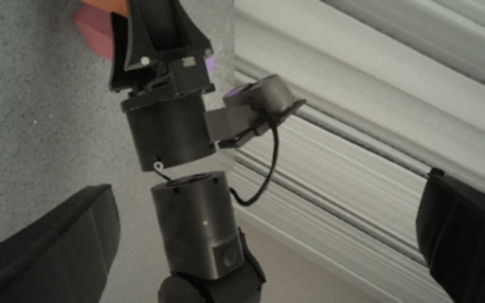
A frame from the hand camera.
(1) For the next grasp on the spot at pixel (95, 13), shift left or shift right?
Solution: left
(2) Along the approach axis, how far is the spot at pixel (215, 201) ahead of the jaws?
Solution: approximately 12.9 centimetres
(3) Is the spot at pixel (138, 43) beyond where the jaws end up after a 6.1 centimetres advance along their pointing direction? Answer yes or no.
Solution: yes
(4) Before approaching the spot at pixel (138, 43), how far must I move horizontally and vertically to be lined up?
Solution: left by 7.0 centimetres; up by 2.3 centimetres
